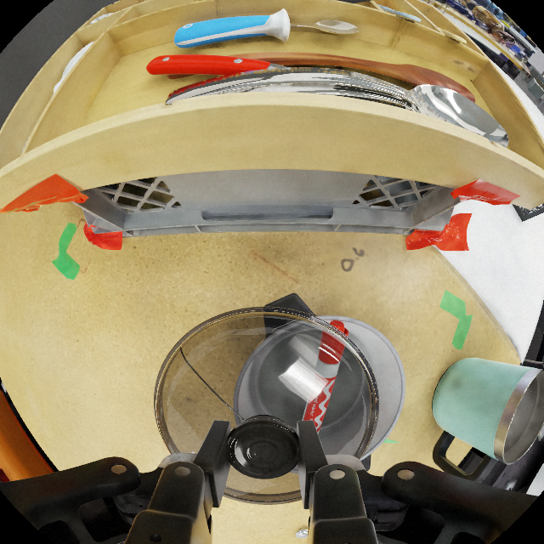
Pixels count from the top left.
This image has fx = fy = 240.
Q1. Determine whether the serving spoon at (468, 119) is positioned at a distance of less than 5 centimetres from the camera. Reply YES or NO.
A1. NO.

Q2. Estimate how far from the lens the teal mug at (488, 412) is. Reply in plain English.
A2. 11.4 centimetres or so.

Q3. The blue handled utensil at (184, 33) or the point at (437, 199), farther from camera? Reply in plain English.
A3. the point at (437, 199)

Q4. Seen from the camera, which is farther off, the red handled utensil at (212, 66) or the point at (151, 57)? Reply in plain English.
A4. That's the point at (151, 57).

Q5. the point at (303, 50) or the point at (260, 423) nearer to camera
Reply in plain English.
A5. The point at (260, 423) is closest.

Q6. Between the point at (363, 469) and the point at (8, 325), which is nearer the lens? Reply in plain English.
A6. The point at (363, 469) is closer to the camera.

